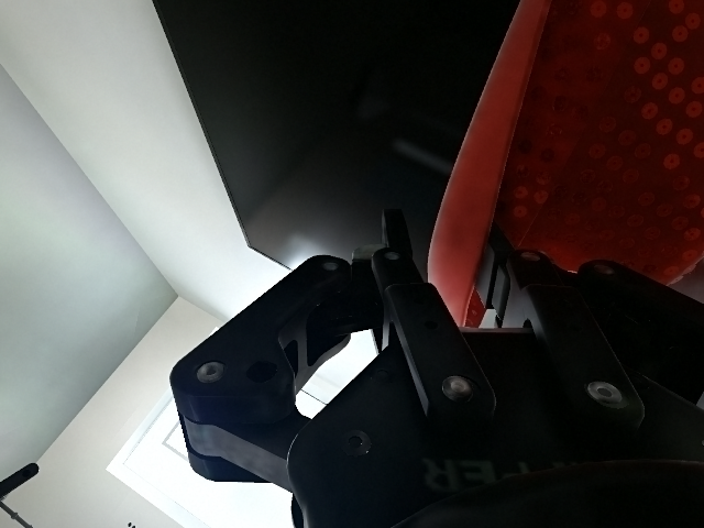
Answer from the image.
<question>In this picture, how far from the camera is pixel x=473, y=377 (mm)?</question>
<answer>Estimated at 76 millimeters.</answer>
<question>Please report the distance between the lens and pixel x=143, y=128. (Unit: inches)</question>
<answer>Around 56.1 inches.</answer>
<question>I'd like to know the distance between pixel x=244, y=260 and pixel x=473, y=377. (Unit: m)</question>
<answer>My estimate is 1.915 meters.</answer>
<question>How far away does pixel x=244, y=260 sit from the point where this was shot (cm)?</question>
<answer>Roughly 192.4 centimeters.</answer>
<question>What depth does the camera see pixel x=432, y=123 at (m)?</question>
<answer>Pixel x=432, y=123 sits about 0.492 meters away.</answer>
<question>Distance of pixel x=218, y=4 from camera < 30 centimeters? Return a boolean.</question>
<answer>false</answer>
